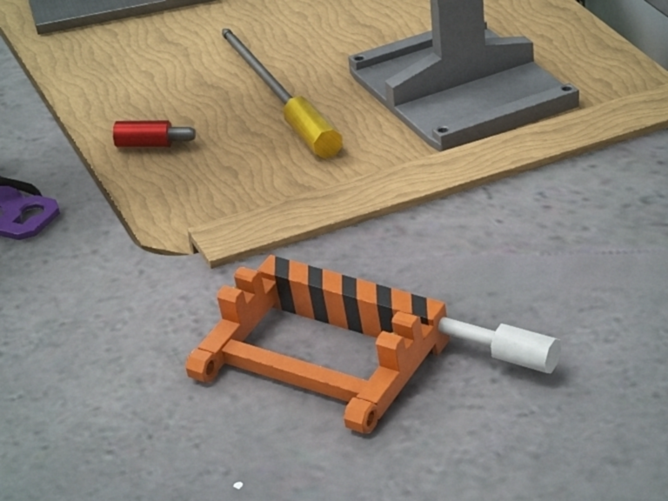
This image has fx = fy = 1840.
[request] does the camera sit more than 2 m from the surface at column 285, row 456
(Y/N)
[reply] N
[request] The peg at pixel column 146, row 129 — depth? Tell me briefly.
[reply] Roughly 0.997 m from the viewpoint.
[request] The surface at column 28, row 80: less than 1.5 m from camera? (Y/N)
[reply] Y
